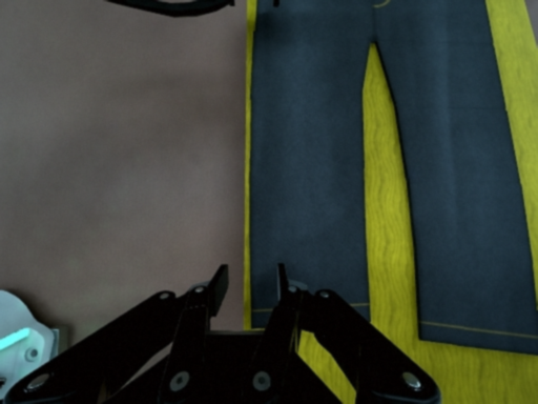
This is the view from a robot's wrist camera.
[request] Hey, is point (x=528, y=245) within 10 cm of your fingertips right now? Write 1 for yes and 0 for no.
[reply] 0
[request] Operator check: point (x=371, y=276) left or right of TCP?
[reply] Hmm, right.
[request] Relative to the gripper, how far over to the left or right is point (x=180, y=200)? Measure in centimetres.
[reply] My estimate is 12.4 cm left.
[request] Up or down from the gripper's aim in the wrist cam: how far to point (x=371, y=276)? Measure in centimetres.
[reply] 1.1 cm down in the wrist view.
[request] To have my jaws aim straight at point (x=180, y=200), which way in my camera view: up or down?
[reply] It's up.
